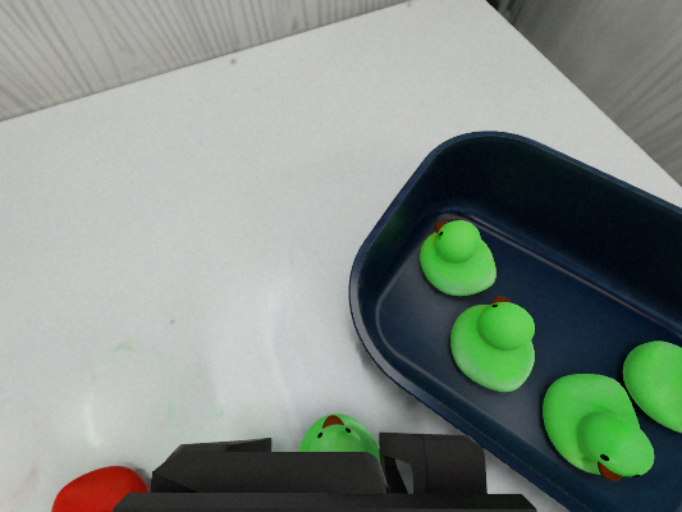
(1) Where along the depth axis is the point at <443, 37>, counting from the camera?
Options: 136 millimetres | 87 millimetres | 333 millimetres | 213 millimetres
Solution: 333 millimetres
(2) Estimate, in the real 3D scene, the distance from the point at <15, 257> to the green rubber duck at <587, 415>.
Options: 390 millimetres | 653 millimetres
Solution: 390 millimetres
(3) Estimate the camera's range to the green rubber duck at <587, 415>.
Options: 173 millimetres | 372 millimetres
Solution: 173 millimetres
(4) Any idea how far the point at <310, 242> is from the point at <681, 429>?
Options: 150 millimetres | 403 millimetres | 245 millimetres
Solution: 245 millimetres
(5) The point at <265, 347> is how far from the camera?
Options: 64 millimetres | 205 millimetres | 114 millimetres | 35 millimetres
Solution: 205 millimetres
(6) farther from camera: the point at <92, 99> or the point at <196, 366>?
Options: the point at <92, 99> | the point at <196, 366>
Solution: the point at <92, 99>
(7) I'm wondering how far the point at <196, 366> is from the point at <92, 99>.
Options: 1031 millimetres | 278 millimetres | 535 millimetres
Solution: 278 millimetres
(8) So how far is the point at <443, 37> from the point at <265, 347>?
Options: 113 millimetres | 243 millimetres | 166 millimetres | 356 millimetres
Solution: 356 millimetres
